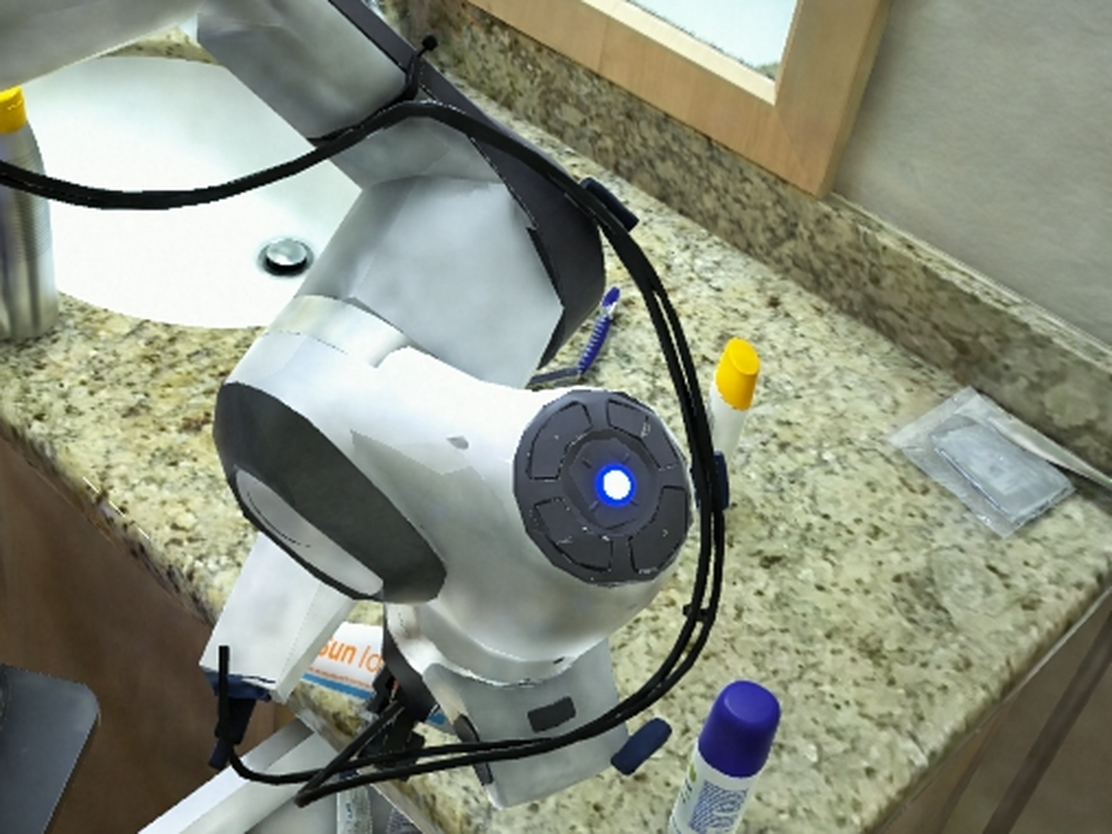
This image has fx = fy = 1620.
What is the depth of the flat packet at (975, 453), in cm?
115.1
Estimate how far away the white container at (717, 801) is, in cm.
84.6
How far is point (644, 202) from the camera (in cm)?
133.6
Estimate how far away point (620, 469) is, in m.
0.55
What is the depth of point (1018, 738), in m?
1.34
